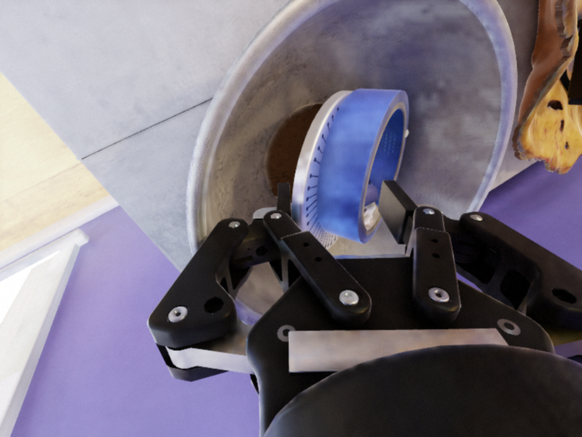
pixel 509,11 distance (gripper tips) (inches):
8
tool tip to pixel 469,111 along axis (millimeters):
25
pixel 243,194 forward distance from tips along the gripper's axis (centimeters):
1
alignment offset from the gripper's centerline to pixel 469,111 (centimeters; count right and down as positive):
(9, -4)
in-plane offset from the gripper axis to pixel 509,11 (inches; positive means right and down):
(6, -4)
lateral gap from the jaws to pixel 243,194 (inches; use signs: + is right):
-2
